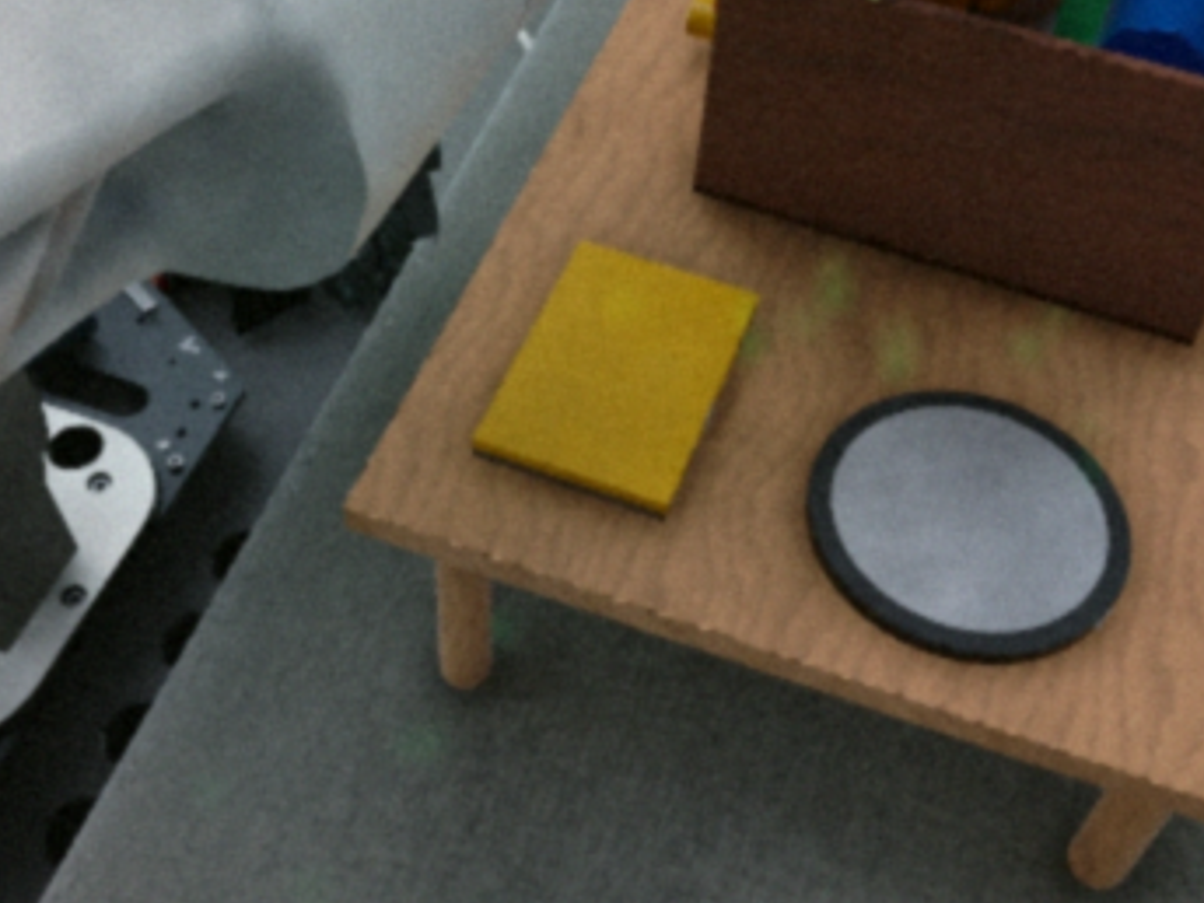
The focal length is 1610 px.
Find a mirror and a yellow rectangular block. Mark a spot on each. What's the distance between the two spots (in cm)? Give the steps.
Mirror: at (929, 558), depth ≈ 35.4 cm
Yellow rectangular block: at (649, 404), depth ≈ 37.9 cm
Difference in the image plane ≈ 6.8 cm
Depth difference = 37.9 - 35.4 = 2.5 cm
Total distance = √(difference in the image plane² + depth difference²) = √(6.8² + 2.5²) = 7.2 cm
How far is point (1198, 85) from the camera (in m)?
0.349
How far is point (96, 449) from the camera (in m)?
0.790
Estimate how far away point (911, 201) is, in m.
0.404
